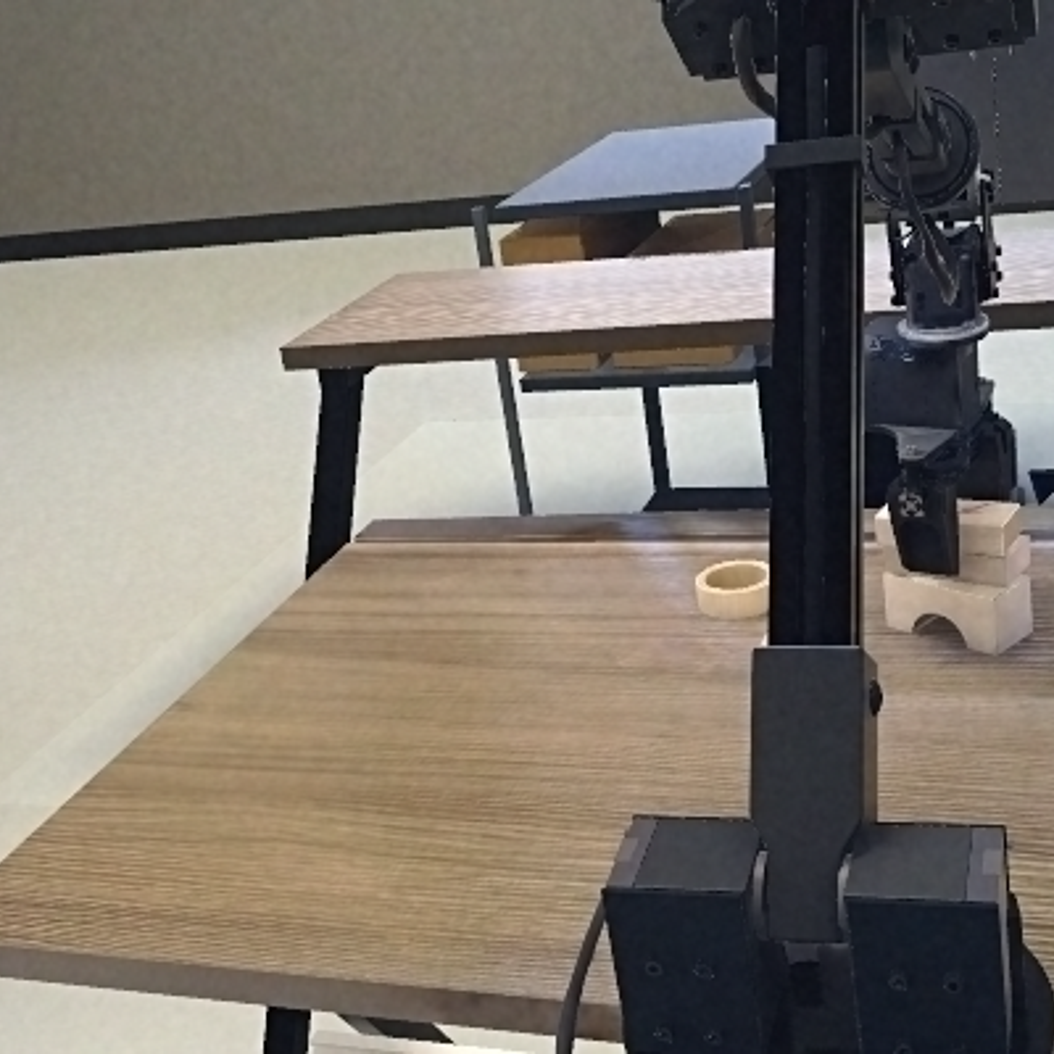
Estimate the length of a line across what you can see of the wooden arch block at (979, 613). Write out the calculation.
Physical size ≈ 6.8 cm
Endpoints: (885, 612), (1032, 615)
Size in pixels = sqrt((1032 - 885)^2 + (615 - 612)^2) = 147 px
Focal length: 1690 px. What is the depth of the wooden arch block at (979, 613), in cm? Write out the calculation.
Distance from the camera = focal length * physical size / size in pixels = 1690 * 6.8 / 147 = 78.2 cm
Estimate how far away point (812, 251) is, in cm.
42.6
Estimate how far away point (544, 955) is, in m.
0.61
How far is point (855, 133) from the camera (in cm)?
43.1
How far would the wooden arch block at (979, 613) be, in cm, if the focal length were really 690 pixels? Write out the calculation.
Distance from the camera = focal length * physical size / size in pixels = 690 * 6.8 / 147 = 31.9 cm
